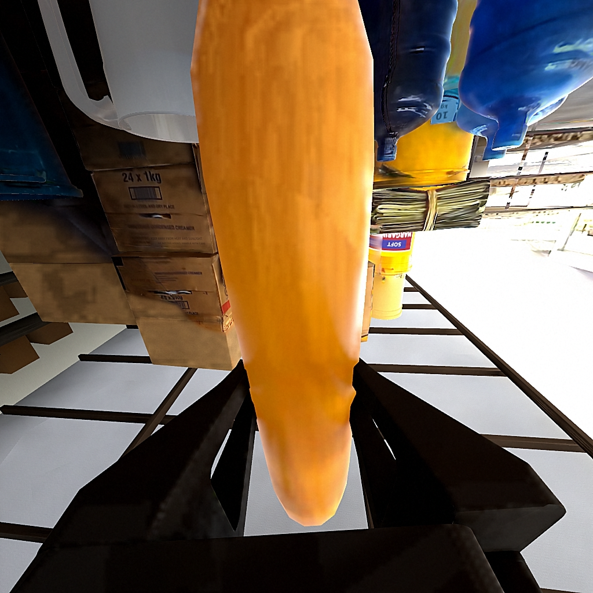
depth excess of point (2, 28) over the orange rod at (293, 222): 0.478 m.
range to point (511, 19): 0.426 m.
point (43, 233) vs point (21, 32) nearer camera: Point (21, 32).
